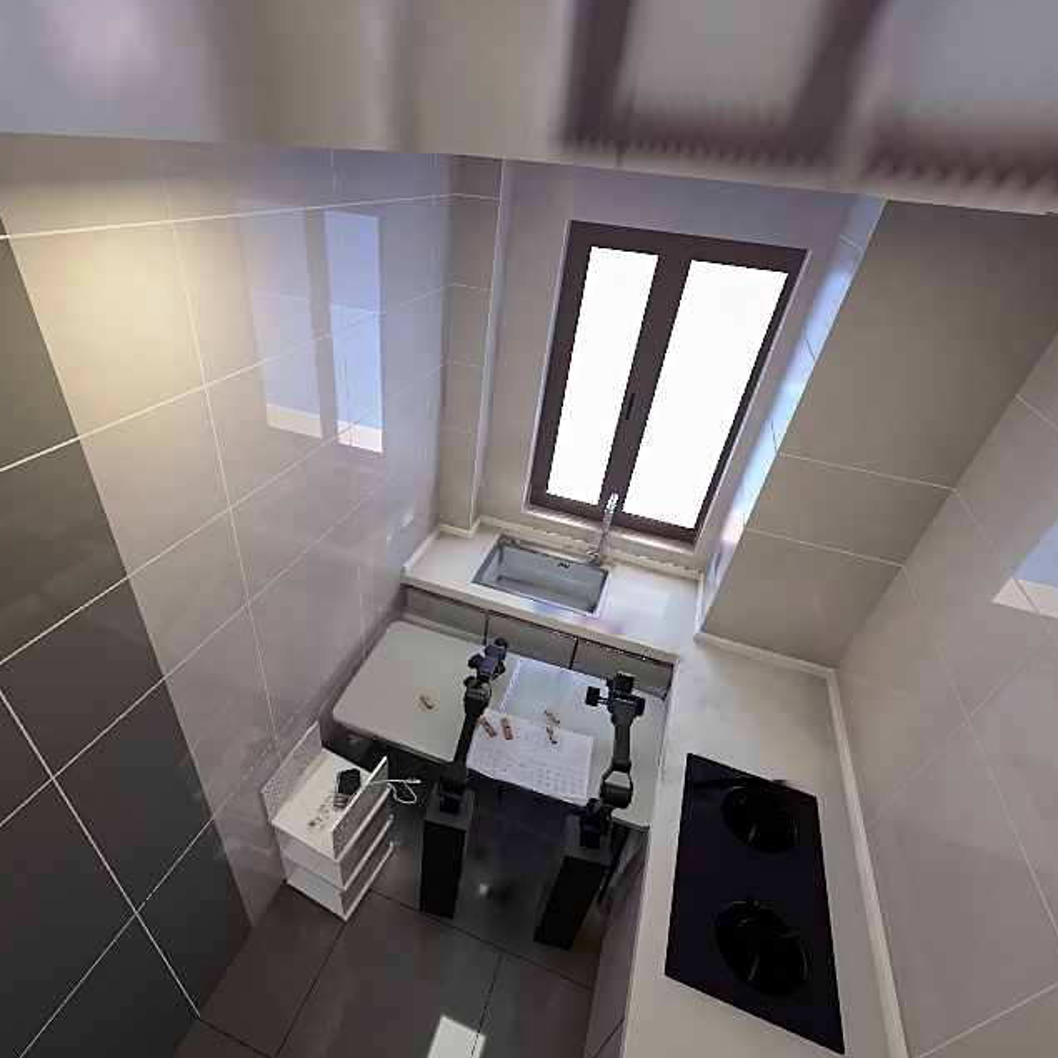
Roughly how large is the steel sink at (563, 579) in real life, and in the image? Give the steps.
Real size ≈ 60.1 cm
Endpoints: (486, 557), (608, 592)
Size in the image = √((608 − 486)² + (592 − 557)²) = 127 px
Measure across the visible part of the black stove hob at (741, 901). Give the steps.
Real size ≈ 43.1 cm
Endpoints: (673, 894), (829, 910)
Size in the image = √((829 − 673)² + (910 − 894)²) = 157 px
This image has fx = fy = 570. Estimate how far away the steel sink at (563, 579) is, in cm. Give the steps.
Distance from the camera = focal length × real size / size in the image = 570 × 60.1 / 127 = 269.7 cm
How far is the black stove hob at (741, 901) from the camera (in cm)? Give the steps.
Distance from the camera = focal length × real size / size in the image = 570 × 43.1 / 157 = 156.5 cm
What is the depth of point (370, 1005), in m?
2.025
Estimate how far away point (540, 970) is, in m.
2.150
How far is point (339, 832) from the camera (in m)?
1.893
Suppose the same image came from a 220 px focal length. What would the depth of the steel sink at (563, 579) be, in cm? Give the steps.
Distance from the camera = focal length × real size / size in the image = 220 × 60.1 / 127 = 104.1 cm
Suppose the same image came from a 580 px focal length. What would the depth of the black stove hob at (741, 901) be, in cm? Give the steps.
Distance from the camera = focal length × real size / size in the image = 580 × 43.1 / 157 = 159.2 cm
